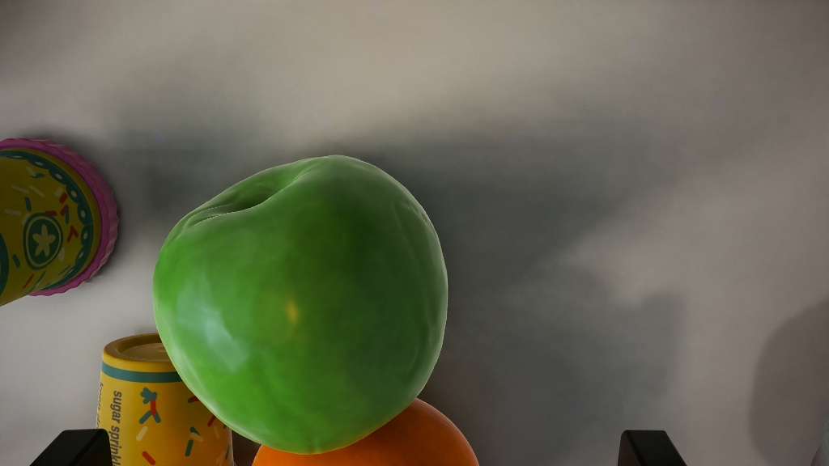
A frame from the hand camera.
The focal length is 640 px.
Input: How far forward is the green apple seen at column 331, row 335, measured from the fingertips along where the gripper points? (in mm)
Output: About 24 mm, forward only.
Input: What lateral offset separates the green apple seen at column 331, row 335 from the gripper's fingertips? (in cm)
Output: Just about 1.0 cm left.
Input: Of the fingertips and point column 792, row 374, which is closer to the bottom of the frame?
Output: The fingertips are closer to the bottom edge than point column 792, row 374.
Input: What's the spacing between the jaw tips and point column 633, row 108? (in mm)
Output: About 137 mm straight-line.
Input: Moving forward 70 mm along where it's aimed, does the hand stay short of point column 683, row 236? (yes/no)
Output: yes
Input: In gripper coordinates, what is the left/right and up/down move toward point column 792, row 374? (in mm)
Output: Go 141 mm right and 40 mm down.
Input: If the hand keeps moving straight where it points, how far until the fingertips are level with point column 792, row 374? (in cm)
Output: About 9.6 cm.
